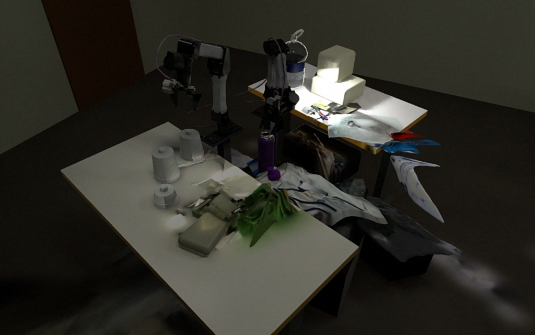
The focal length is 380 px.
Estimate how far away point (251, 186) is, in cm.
176.8
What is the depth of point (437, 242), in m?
2.095
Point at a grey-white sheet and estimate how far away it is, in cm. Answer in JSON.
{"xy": [382, 128], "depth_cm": 206.4}
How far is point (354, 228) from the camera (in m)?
1.877
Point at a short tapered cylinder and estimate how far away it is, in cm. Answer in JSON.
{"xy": [169, 194], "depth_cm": 163.1}
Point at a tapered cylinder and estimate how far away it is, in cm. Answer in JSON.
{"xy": [166, 171], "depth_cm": 174.8}
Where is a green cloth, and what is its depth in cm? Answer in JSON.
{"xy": [271, 213], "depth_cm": 161.7}
